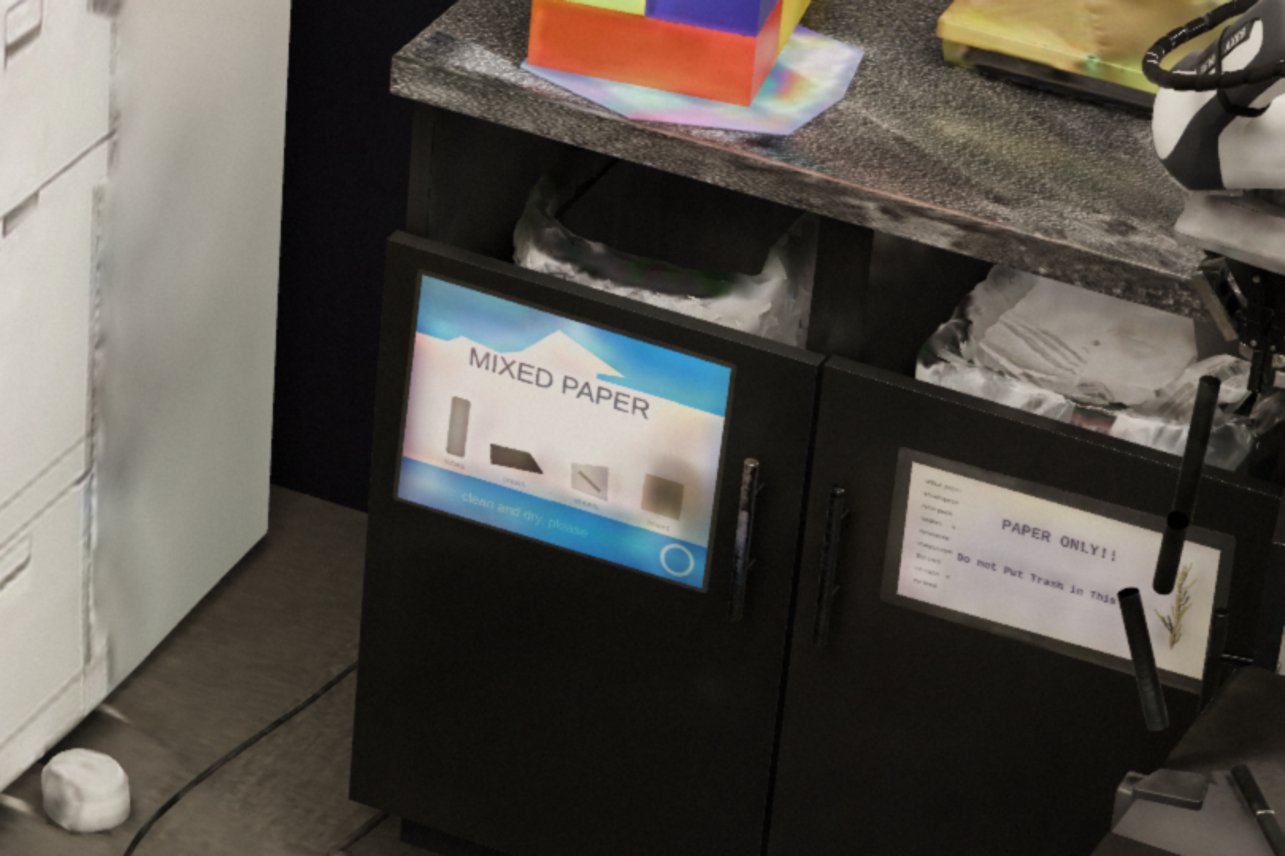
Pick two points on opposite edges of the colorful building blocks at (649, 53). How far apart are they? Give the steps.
Actual size ~ 20.7 cm
Edge pixels: (528, 53), (776, 53)
Apparent size = 776 - 528 = 248 px
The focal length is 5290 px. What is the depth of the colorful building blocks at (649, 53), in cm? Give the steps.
Depth = focal length * actual size / apparent size = 5290 * 20.7 / 248 = 441.5 cm
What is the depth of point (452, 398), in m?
4.554
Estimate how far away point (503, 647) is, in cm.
465.2
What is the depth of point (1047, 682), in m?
4.414
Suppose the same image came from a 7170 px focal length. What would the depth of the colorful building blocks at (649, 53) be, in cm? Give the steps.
Depth = focal length * actual size / apparent size = 7170 * 20.7 / 248 = 598.5 cm
